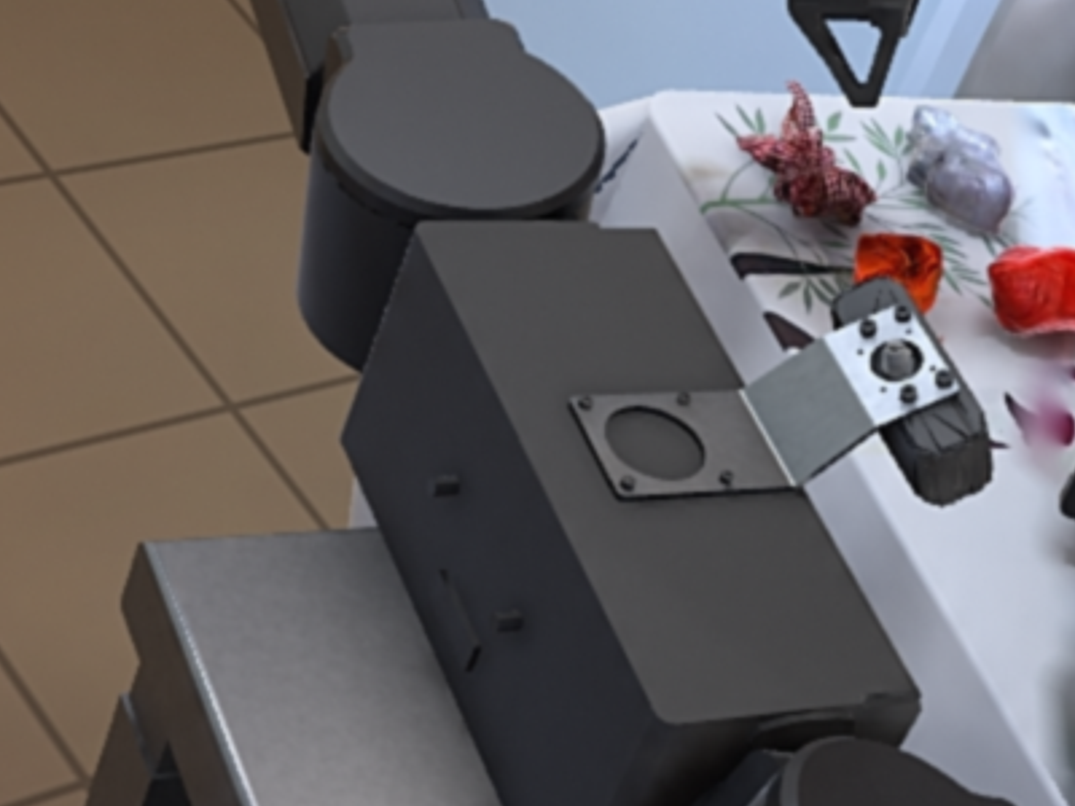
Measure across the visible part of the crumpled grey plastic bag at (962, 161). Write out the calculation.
Actual size ≈ 5.7 cm
Edges: (939, 209), (978, 131)
Size in pixels = √((978 − 939)² + (209 − 131)²) = 87 px
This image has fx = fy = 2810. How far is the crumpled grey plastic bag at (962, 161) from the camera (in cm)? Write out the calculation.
Depth = focal length × actual size / size in pixels = 2810 × 5.7 / 87 = 184.1 cm
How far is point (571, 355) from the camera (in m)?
1.080
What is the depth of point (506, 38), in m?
1.216
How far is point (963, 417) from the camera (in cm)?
107.0
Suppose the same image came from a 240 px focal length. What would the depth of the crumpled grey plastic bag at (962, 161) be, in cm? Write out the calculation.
Depth = focal length × actual size / size in pixels = 240 × 5.7 / 87 = 15.7 cm
